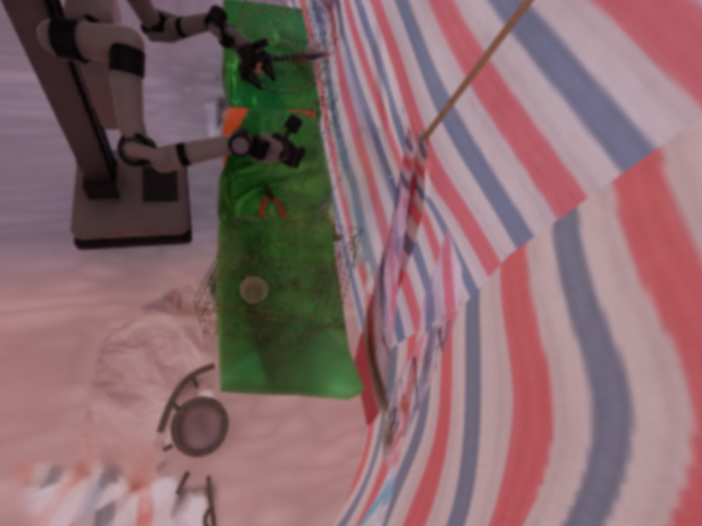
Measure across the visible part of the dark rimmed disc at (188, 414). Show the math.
Actual size ~ 22.8 cm
Edge pixels: (160, 422), (222, 406)
Apparent size = sqrt((222 - 160)**2 + (422 - 406)**2) = 64 px
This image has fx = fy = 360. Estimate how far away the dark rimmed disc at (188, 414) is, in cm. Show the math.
Depth = focal length * actual size / apparent size = 360 * 22.8 / 64 = 128.2 cm
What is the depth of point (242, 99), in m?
1.827
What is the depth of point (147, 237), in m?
1.618
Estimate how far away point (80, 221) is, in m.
1.496
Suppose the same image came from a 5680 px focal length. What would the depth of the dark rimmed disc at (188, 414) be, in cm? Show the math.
Depth = focal length * actual size / apparent size = 5680 * 22.8 / 64 = 2023.5 cm
